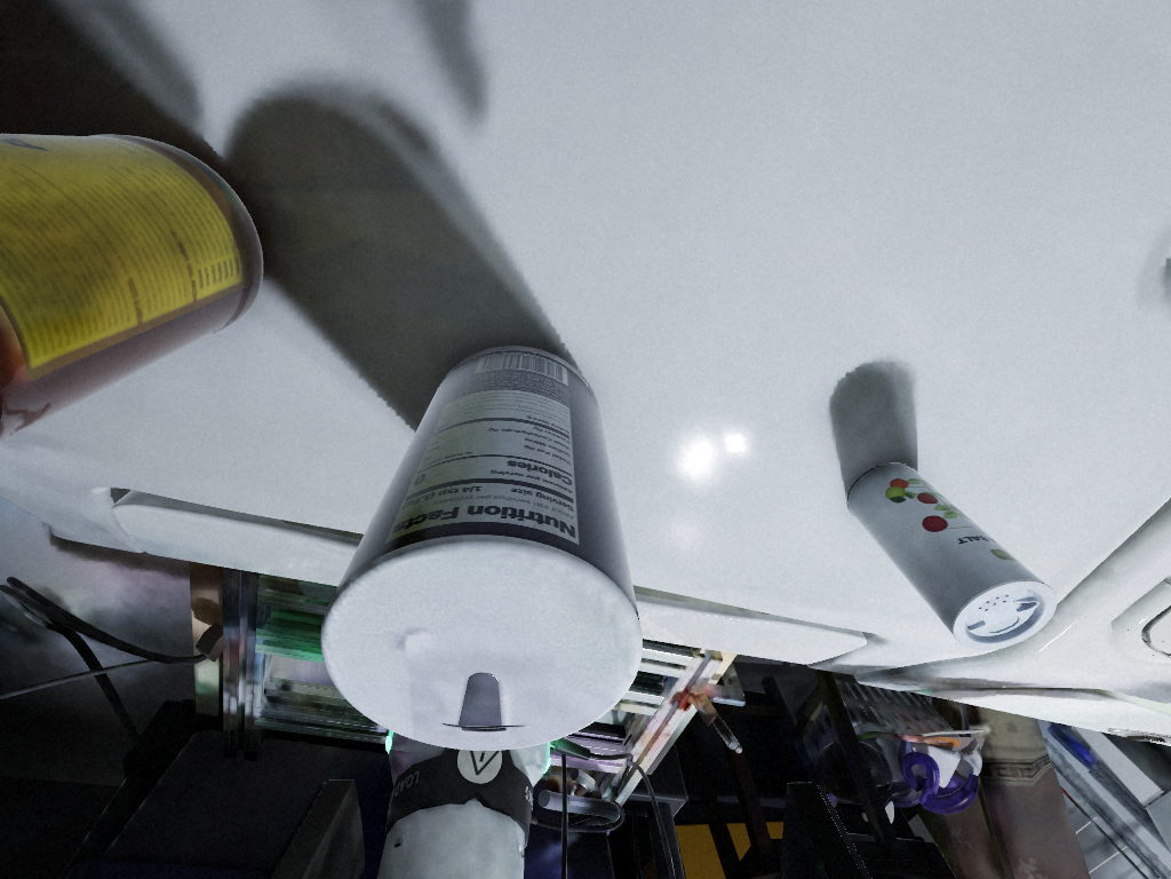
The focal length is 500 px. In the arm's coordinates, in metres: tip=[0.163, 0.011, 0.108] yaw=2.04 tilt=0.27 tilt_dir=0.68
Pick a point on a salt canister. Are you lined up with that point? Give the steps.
Salt canister: pixel (467, 632)
Spot straight below the gripper: (569, 659)
Gap right in the image ≈ -0.026 m
Gap up in the image ≈ 0.012 m
Image right, in the arm's axes = (cos(yaw), sin(yaw)) = (cos(2.04), sin(2.04)) = (-0.452, 0.892)
Image up, in the arm's axes = (-sin(yaw), cos(yaw)) = (-0.892, -0.452)
Move = gap right · image right + gap up · image up = -0.026 · (-0.452, 0.892) + 0.012 · (-0.892, -0.452) = (0.001, -0.029) m
New position = tip + move = (0.163, 0.011) + (0.001, -0.029) = (0.164, -0.018) m
Distance to move = √(0.001² + (-0.029)²) = 0.029 m
Lined up (within 0.02 m)? 0.029 ≥ 0.02, so no
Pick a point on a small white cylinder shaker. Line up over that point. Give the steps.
Small white cylinder shaker: pixel (997, 618)
Spot straight below the gripper: (569, 659)
Gap right in the image ≈ 0.182 m
Gap up in the image ≈ -0.051 m (measured parallel to the ground, though from here the point appears above the landing spot)
Image right, in the arm's axes = (cos(yaw), sin(yaw)) = (cos(2.04), sin(2.04)) = (-0.452, 0.892)
Image up, in the arm's axes = (-sin(yaw), cos(yaw)) = (-0.892, -0.452)
Move = gap right · image right + gap up · image up = 0.182 · (-0.452, 0.892) + (-0.051) · (-0.892, -0.452) = (-0.037, 0.185) m
New position = tip + move = (0.163, 0.011) + (-0.037, 0.185) = (0.126, 0.196) m
Distance to move = √((-0.037)² + 0.185²) = 0.189 m
Lined up already (within 0.02 m)? 0.189 ≥ 0.02, so no
